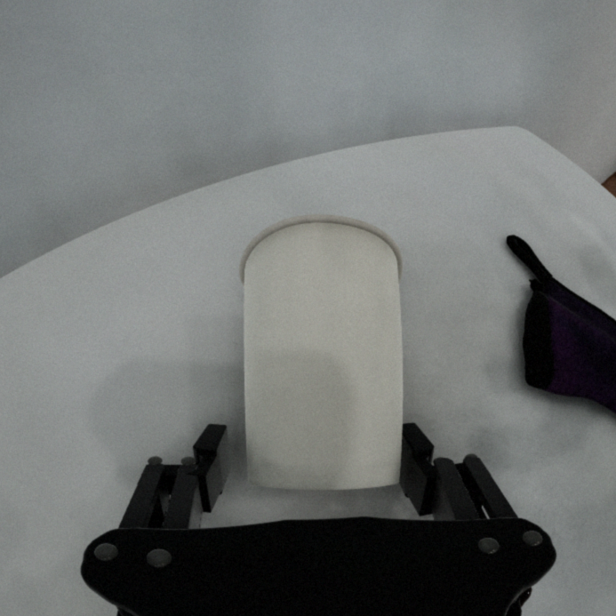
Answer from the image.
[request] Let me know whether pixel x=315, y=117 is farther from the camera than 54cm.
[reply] No
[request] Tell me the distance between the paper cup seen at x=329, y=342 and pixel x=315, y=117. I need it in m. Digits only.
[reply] 0.241
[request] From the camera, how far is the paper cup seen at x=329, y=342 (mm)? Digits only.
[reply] 90
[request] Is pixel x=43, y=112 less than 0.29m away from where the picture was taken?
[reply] Yes
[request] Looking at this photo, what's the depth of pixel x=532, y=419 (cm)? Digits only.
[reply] 13.7
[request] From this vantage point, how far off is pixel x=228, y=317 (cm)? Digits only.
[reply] 16.3
